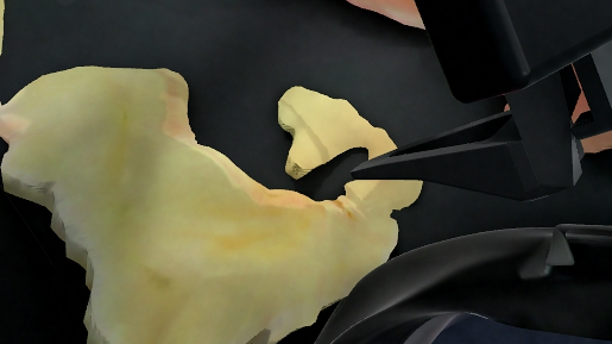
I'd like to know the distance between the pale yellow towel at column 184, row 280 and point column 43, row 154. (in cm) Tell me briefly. Best guess: 14.2 centimeters.
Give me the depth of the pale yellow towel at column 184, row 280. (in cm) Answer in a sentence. I'd say 48.5 centimeters.
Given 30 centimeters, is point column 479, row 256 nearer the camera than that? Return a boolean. False
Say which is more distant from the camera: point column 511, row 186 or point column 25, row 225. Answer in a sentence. That's point column 25, row 225.
